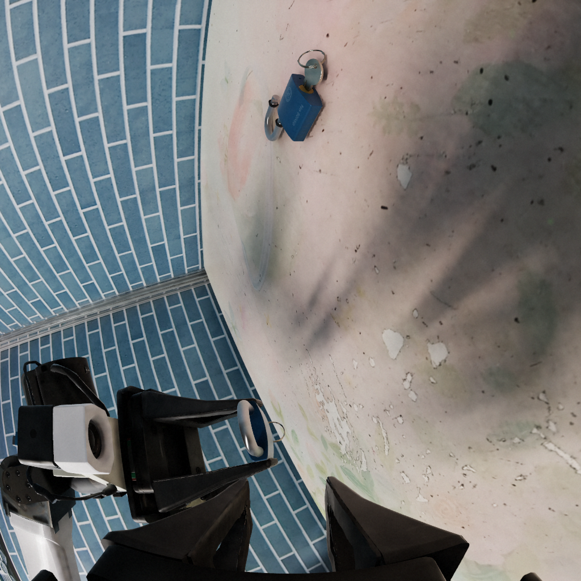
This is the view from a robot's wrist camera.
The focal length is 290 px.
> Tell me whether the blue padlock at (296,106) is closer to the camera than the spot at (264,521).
Yes.
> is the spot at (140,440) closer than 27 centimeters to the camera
Yes.
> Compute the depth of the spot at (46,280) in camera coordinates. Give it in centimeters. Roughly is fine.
51 centimeters.
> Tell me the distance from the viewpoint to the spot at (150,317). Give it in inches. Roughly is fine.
28 inches.
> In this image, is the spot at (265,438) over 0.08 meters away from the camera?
Yes.
